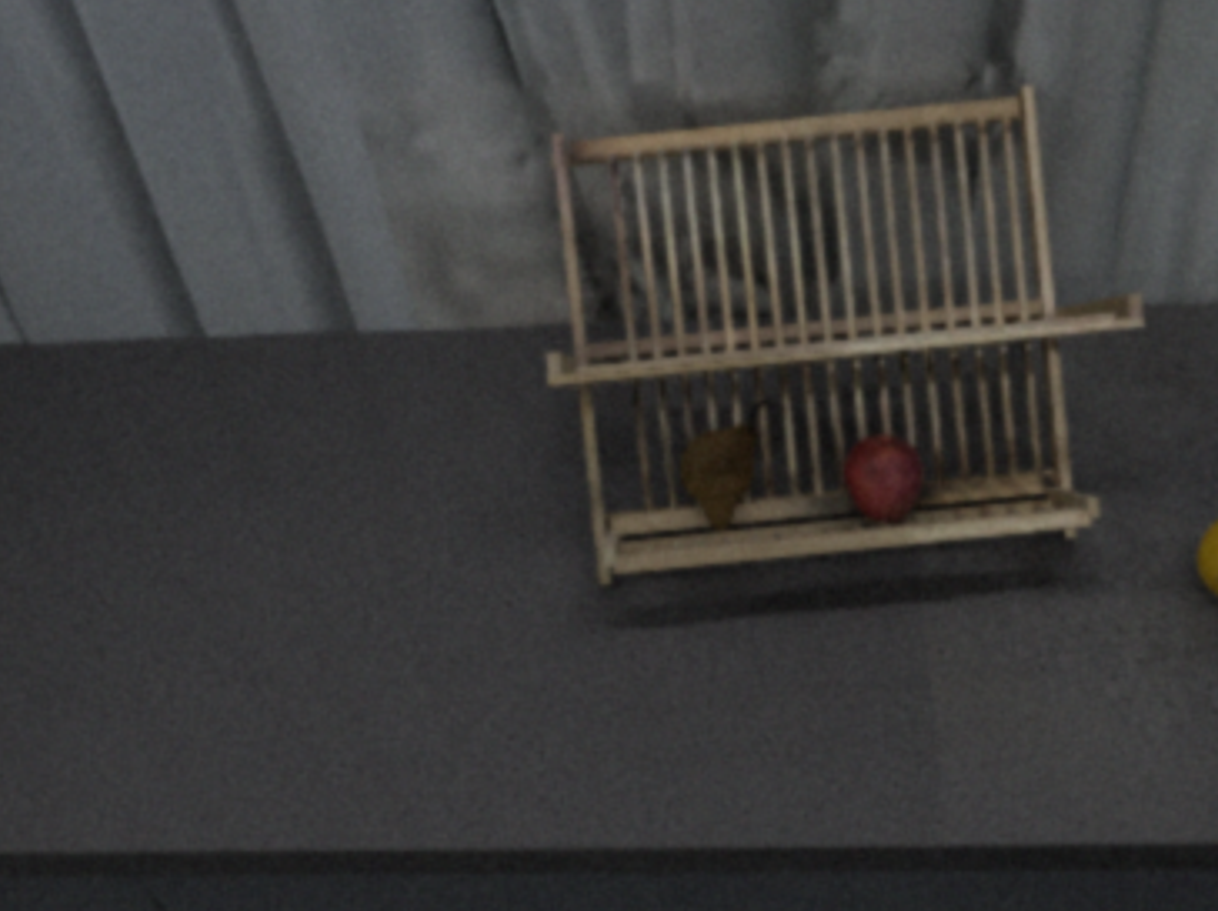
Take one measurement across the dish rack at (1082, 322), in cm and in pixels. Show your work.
Physical size ≈ 44.8 cm
Edge pixels: (547, 361), (1140, 301)
Size in the image = √((1140 − 547)² + (361 − 301)²) = 596 px
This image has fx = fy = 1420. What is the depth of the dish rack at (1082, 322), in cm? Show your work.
Depth = focal length × physical size ÷ size in the image = 1420 × 44.8 ÷ 596 = 106.7 cm
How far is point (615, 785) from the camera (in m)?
1.13
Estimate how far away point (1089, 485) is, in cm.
130.1
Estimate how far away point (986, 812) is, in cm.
109.2
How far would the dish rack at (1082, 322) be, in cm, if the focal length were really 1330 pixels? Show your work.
Depth = focal length × physical size ÷ size in the image = 1330 × 44.8 ÷ 596 = 100.0 cm
